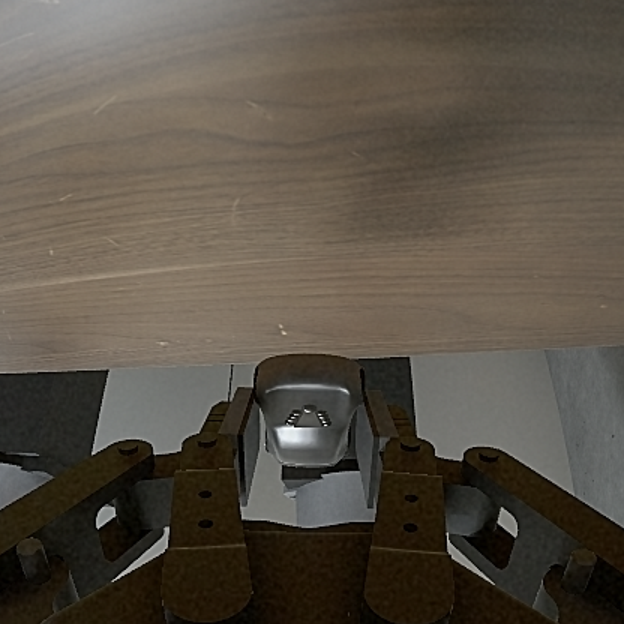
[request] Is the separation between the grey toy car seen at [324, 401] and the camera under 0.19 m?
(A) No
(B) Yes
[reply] B
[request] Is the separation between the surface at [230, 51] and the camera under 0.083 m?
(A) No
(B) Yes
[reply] A
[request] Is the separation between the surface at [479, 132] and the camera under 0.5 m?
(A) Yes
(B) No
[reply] A
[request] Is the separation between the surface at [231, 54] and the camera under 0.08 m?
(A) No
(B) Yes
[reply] A
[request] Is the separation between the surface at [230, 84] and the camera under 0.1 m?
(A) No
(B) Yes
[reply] A
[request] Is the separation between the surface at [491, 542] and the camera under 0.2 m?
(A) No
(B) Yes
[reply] B
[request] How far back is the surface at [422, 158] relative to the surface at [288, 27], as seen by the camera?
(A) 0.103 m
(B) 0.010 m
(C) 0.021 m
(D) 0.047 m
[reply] D
